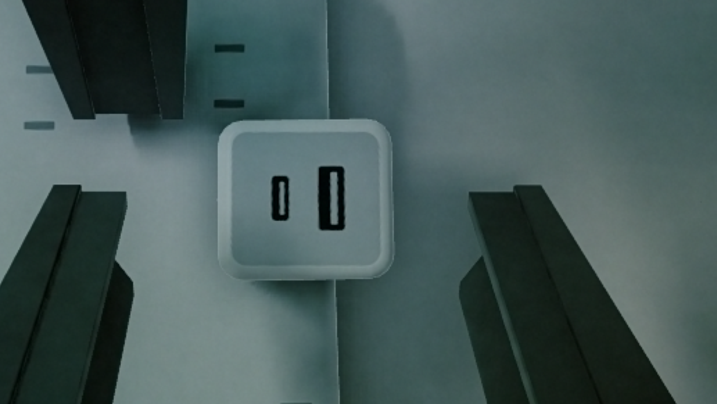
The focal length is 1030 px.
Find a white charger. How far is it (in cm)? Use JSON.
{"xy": [279, 211], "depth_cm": 20.2}
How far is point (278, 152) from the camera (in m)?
0.204
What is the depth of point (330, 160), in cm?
20.3
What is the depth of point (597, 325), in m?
0.138
